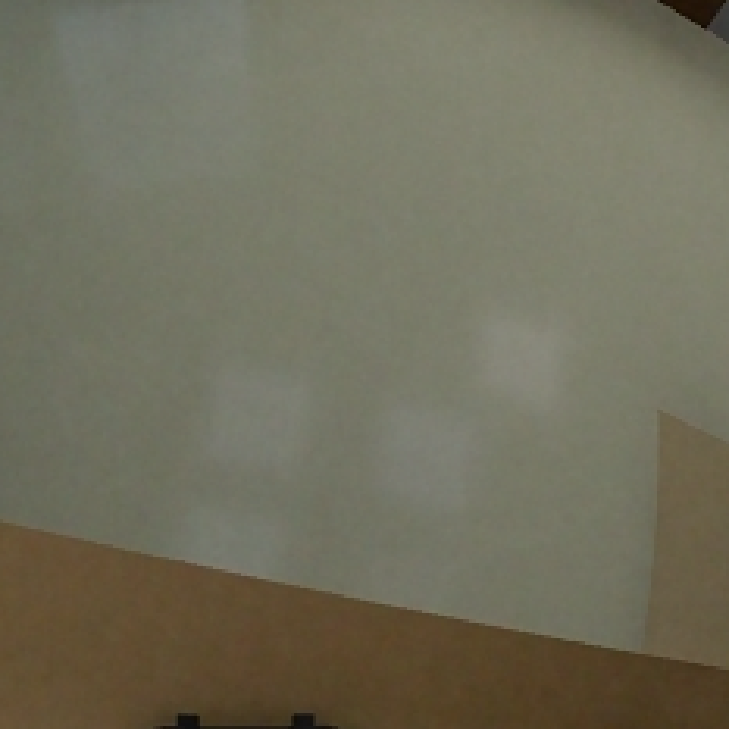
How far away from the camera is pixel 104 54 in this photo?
4.246ft

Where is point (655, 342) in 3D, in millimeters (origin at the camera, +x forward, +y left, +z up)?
(1218, -678, 94)

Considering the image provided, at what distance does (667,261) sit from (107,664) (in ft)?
5.122

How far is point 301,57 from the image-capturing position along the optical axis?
138.6 cm

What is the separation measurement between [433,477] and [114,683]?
0.856 meters

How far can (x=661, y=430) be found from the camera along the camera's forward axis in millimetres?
1118

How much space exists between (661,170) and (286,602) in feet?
6.014

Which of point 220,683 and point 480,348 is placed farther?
point 480,348

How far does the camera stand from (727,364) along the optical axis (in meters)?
1.271

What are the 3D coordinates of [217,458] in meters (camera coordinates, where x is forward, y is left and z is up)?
(0.879, 0.238, -0.150)

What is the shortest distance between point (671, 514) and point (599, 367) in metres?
0.332

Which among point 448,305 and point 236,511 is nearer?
point 236,511

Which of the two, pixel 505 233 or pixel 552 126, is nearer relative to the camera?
pixel 505 233

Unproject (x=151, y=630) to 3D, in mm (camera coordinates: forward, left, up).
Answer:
(127, 55, -69)

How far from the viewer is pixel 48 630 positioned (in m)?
0.120

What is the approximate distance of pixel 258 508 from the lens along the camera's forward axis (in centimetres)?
85.8

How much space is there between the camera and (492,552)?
0.917 m

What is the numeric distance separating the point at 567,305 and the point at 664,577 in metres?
0.586

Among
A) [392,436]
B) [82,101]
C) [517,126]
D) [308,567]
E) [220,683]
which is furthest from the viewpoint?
[517,126]

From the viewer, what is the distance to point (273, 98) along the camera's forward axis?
4.217 feet

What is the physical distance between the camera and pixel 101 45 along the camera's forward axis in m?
1.314

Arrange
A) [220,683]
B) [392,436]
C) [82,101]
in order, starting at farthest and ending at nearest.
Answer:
[82,101] > [392,436] > [220,683]

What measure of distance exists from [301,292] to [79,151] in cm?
62.3
